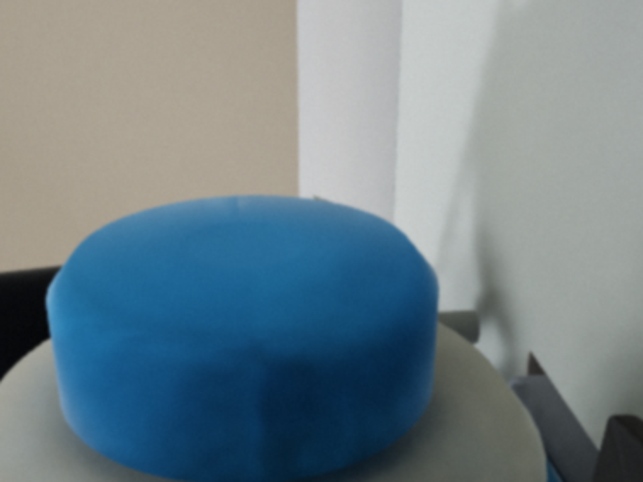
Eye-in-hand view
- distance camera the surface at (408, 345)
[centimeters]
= 12.2
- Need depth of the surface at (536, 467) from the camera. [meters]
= 0.136
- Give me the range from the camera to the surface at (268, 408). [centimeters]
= 11.2
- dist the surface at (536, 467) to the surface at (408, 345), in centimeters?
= 3.3
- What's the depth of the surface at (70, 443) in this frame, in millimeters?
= 132
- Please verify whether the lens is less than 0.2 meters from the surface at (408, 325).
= yes
